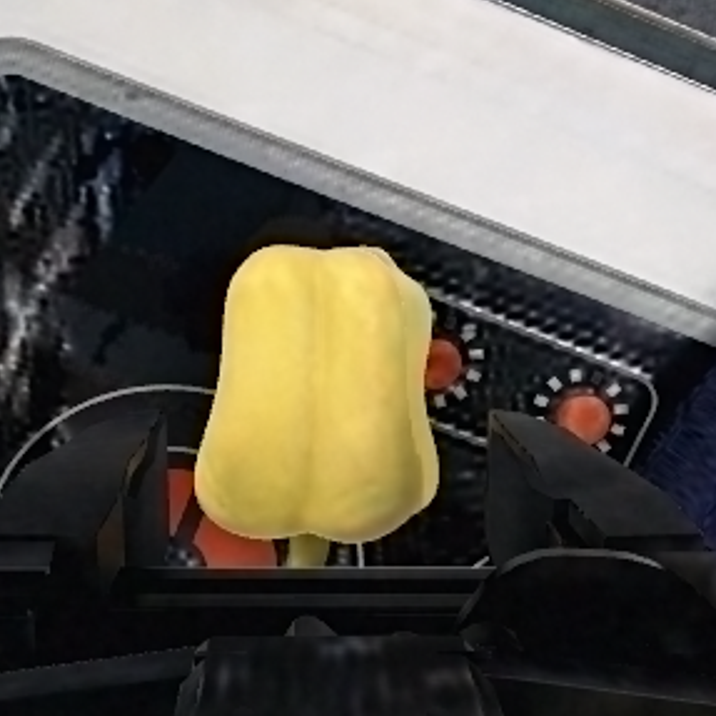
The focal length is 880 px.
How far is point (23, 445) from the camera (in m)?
0.20
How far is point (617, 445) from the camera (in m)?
0.20
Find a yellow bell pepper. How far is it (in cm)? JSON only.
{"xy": [320, 380], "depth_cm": 16.0}
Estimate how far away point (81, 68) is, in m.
0.19
